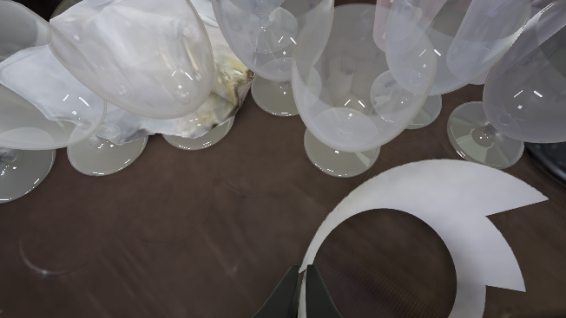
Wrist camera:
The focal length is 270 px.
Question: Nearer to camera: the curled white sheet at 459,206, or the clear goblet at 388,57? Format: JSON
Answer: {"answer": "curled white sheet"}

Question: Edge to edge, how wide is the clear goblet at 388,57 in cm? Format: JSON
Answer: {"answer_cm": 7.6}

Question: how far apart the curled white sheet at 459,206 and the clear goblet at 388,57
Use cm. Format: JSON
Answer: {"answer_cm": 10.2}

